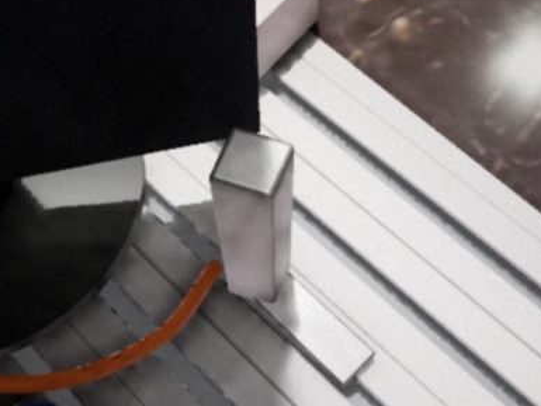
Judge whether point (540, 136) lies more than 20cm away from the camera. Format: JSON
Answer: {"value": true}
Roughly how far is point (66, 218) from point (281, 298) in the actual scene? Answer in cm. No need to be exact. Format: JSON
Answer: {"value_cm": 10}
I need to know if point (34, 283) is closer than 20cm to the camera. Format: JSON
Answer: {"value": false}
